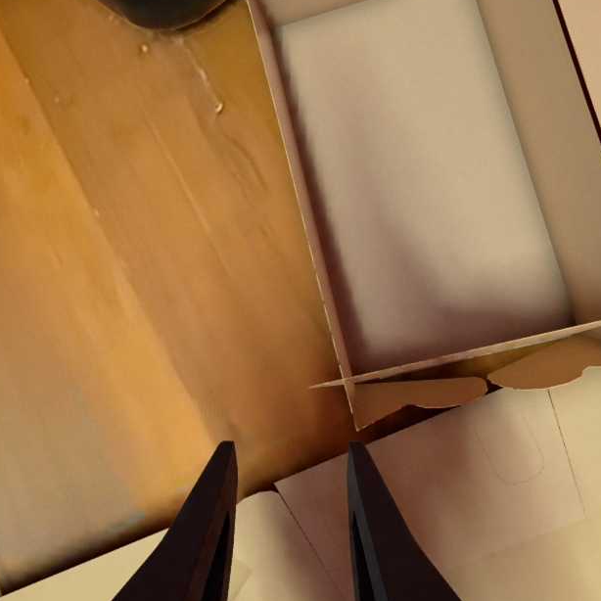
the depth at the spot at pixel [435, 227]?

The depth is 0.204 m.

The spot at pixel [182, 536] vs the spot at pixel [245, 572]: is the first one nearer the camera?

yes

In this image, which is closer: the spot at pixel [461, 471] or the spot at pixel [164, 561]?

Closer: the spot at pixel [164, 561]

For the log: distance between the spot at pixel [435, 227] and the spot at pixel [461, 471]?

0.097 m or so.

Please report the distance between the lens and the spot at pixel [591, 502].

0.174 m.

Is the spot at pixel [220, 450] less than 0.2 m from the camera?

yes

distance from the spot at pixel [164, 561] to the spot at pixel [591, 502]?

Looks like 0.159 m.

